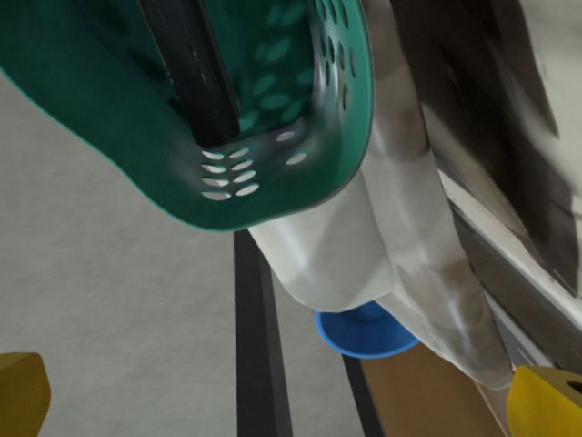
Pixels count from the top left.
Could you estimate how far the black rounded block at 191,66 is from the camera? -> 264 mm
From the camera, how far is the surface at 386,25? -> 313 mm
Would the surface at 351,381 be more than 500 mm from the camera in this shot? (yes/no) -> Yes
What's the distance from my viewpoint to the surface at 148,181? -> 261 mm
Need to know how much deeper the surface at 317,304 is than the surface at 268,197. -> 175 mm
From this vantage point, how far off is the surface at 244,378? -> 516 mm
